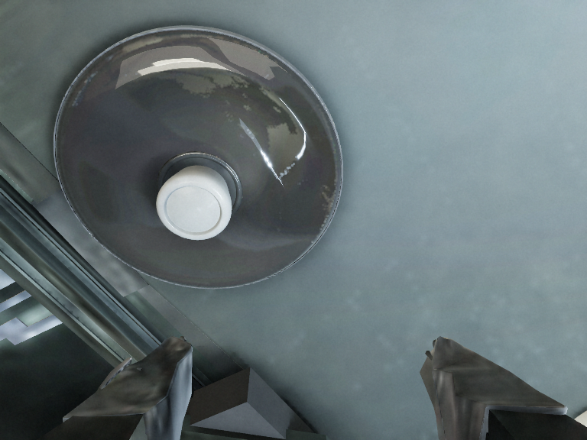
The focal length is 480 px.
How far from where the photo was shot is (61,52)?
17.7 centimetres

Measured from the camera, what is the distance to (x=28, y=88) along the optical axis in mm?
184

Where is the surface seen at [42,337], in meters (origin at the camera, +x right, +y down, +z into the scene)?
(-0.134, 0.062, 0.257)

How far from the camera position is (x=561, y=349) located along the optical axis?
0.259 meters

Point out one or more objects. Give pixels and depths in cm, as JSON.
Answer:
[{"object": "toy lid", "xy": [191, 173], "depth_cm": 17.1}]

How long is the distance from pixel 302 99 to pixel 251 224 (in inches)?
2.14

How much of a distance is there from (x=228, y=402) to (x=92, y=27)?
6.87 inches

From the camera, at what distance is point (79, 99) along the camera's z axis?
0.570 feet

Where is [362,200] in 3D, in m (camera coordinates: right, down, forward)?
(0.030, -0.008, 0.210)

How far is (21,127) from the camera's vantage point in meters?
0.193

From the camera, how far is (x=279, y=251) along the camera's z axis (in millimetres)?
206

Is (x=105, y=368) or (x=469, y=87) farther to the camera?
(x=105, y=368)

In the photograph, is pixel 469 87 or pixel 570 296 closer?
pixel 469 87

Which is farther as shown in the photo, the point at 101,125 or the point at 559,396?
the point at 559,396

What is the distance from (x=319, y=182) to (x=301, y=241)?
0.096 feet

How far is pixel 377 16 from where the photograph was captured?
17.0 centimetres

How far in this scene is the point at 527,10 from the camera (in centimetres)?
16.9

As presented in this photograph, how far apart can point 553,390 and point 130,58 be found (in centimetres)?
28.0
